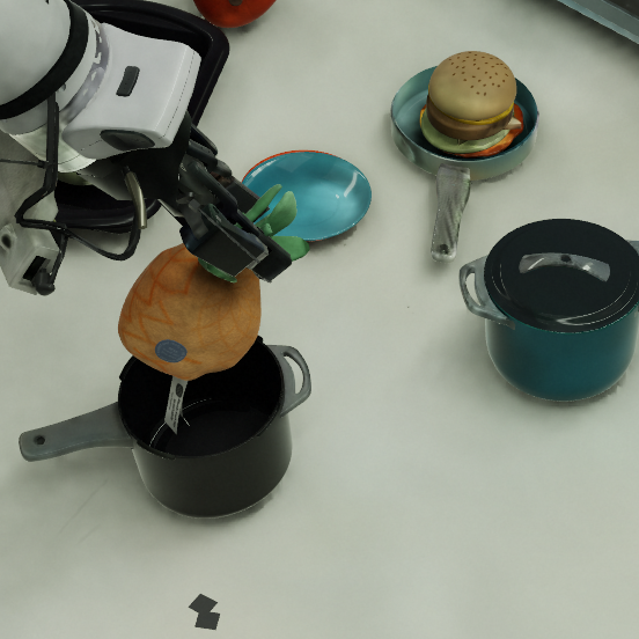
1. Compute the depth of the teal pot at (590, 357) in camera coordinates. Report lengths in m.
2.45
2. How far does the camera sit from the pineapple plushy at (204, 329) (m)?
2.30
3. how about the toy hamburger at (480, 105), is it farther than 3.5 meters from the camera
Nope.
4. What distance is the dark round lid at (559, 254) from the camera at (m)?
2.46
5. Quick sanity check: the spot at (129, 284) more than 1 meter out from the camera?
Yep.
6. The spot at (528, 389) — depth (m)?
2.49
